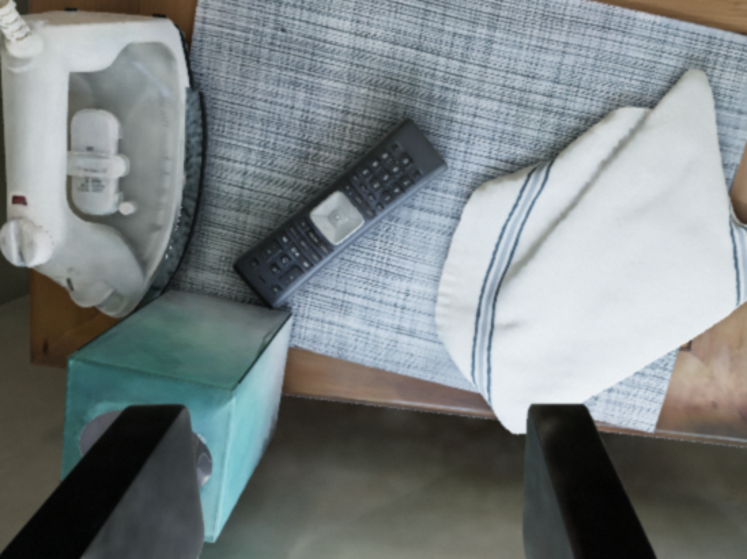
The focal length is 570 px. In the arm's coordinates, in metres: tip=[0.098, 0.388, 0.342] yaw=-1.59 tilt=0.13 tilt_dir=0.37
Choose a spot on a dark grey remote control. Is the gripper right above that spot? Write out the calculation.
Dark grey remote control: at (298, 234)
Spot straight below the gripper: (441, 180)
Error right in the image: about -0.110 m
Error up in the image: about -0.041 m
Image right, in the arm's axes = (cos(yaw), sin(yaw)) = (cos(-1.59), sin(-1.59)) = (-0.019, -1.000)
Image up, in the arm's axes = (-sin(yaw), cos(yaw)) = (1.000, -0.019)
Move = error right * image right + error up * image up = -0.110 * (-0.019, -1.000) + (-0.041) * (1.000, -0.019) = (-0.039, 0.111) m
Goal = tip + move = (0.098, 0.388) + (-0.039, 0.111) = (0.059, 0.499) m
Length of the move = sqrt((-0.039)^2 + 0.111^2) = 0.118 m
Lined up (within 0.02 m)? 0.118 >= 0.02, so no
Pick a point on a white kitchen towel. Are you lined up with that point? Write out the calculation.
White kitchen towel: at (653, 227)
Spot straight below the gripper: (441, 180)
Error right in the image: about 0.170 m
Error up in the image: about -0.036 m
Image right, in the arm's axes = (cos(yaw), sin(yaw)) = (cos(-1.59), sin(-1.59)) = (-0.019, -1.000)
Image up, in the arm's axes = (-sin(yaw), cos(yaw)) = (1.000, -0.019)
Move = error right * image right + error up * image up = 0.170 * (-0.019, -1.000) + (-0.036) * (1.000, -0.019) = (-0.039, -0.169) m
Goal = tip + move = (0.098, 0.388) + (-0.039, -0.169) = (0.059, 0.219) m
Length of the move = sqrt((-0.039)^2 + (-0.169)^2) = 0.173 m
Lined up (within 0.02 m)? 0.173 >= 0.02, so no
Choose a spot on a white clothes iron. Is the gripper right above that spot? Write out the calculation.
White clothes iron: at (71, 154)
Spot straight below the gripper: (441, 180)
Error right in the image: about -0.261 m
Error up in the image: about 0.023 m
Image right, in the arm's axes = (cos(yaw), sin(yaw)) = (cos(-1.59), sin(-1.59)) = (-0.019, -1.000)
Image up, in the arm's axes = (-sin(yaw), cos(yaw)) = (1.000, -0.019)
Move = error right * image right + error up * image up = -0.261 * (-0.019, -1.000) + 0.023 * (1.000, -0.019) = (0.028, 0.261) m
Goal = tip + move = (0.098, 0.388) + (0.028, 0.261) = (0.126, 0.649) m
Length of the move = sqrt(0.028^2 + 0.261^2) = 0.262 m
Lined up (within 0.02 m)? 0.262 >= 0.02, so no
